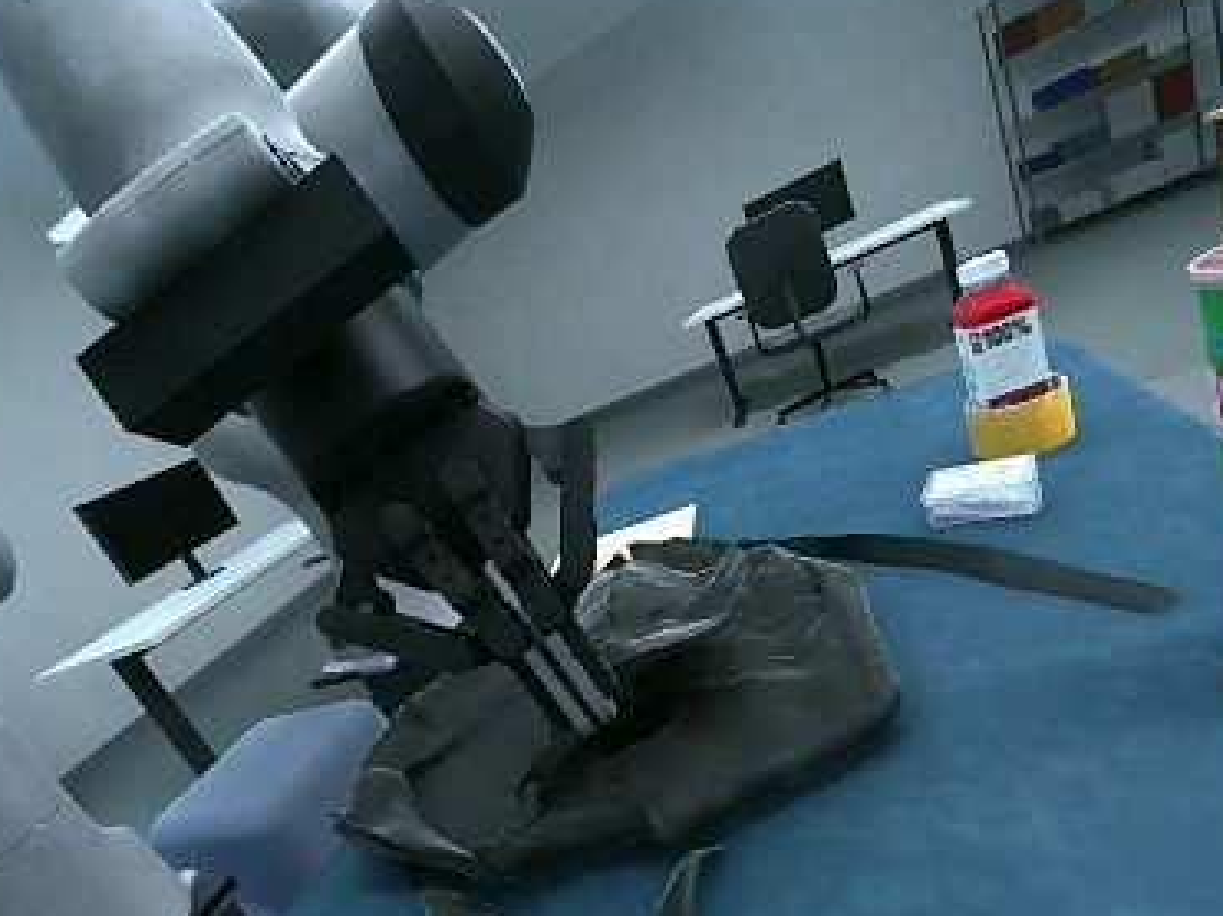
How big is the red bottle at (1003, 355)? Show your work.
Real size ≈ 11.8 cm
Edge pixels: (986, 280), (1015, 404)
Size in the image = sqrt((1015 - 986)^2 + (404 - 280)^2) = 127 px
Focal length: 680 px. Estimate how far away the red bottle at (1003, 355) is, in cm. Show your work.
Distance from the camera = focal length * real size / size in the image = 680 * 11.8 / 127 = 63.2 cm
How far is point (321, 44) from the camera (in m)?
0.398
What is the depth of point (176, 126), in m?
0.223
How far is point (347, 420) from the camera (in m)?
0.220
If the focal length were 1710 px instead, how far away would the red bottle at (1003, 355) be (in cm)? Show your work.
Distance from the camera = focal length * real size / size in the image = 1710 * 11.8 / 127 = 158.9 cm
